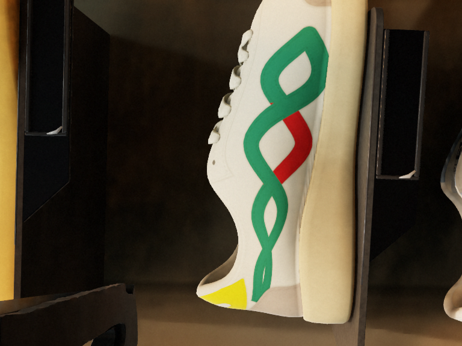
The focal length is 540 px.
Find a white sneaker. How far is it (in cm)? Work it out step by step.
Position in the image: (302, 265)
Edge pixels: (209, 151), (355, 162)
Size in the image = √((355 − 209)² + (162 − 151)²) = 146 px
True size ≈ 8.3 cm
Depth = focal length × true size ÷ size in the image = 540 × 8.3 ÷ 146 = 30.7 cm
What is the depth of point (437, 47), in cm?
41.9
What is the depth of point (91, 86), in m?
0.381
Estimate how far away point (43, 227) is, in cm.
31.0
